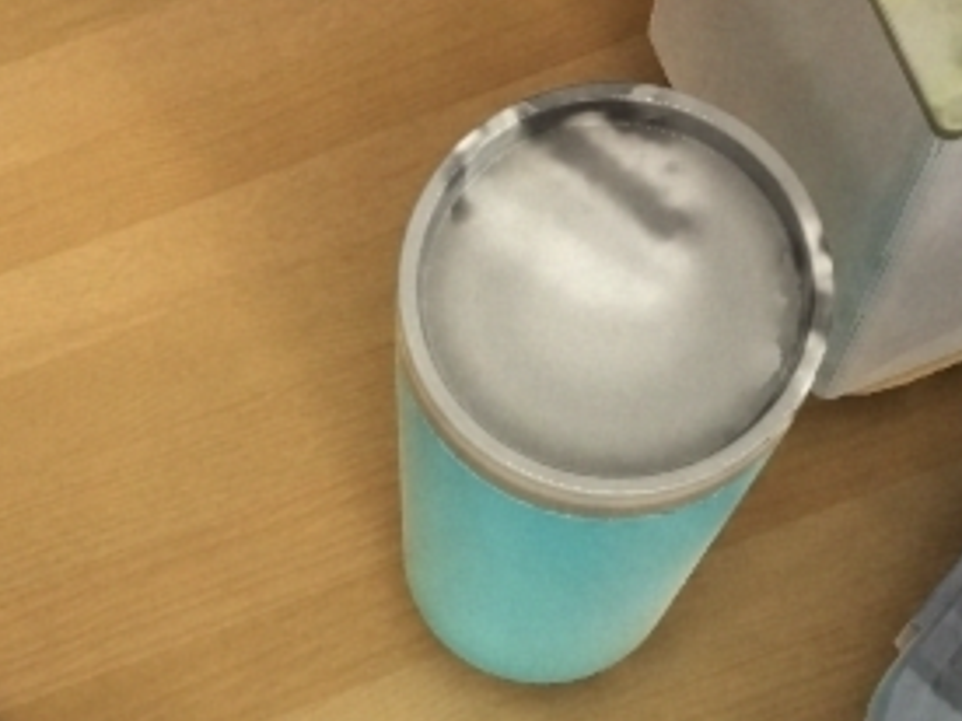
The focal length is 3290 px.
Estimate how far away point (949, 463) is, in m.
0.803
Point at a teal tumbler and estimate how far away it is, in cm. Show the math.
Pixel: (533, 432)
Opposite edges: (395, 381), (814, 381)
Apparent size = 814 - 395 = 419 px
Real size ~ 7.8 cm
Distance from the camera = focal length * real size / apparent size = 3290 * 7.8 / 419 = 61.2 cm
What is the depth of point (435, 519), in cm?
69.2
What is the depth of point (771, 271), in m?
0.625
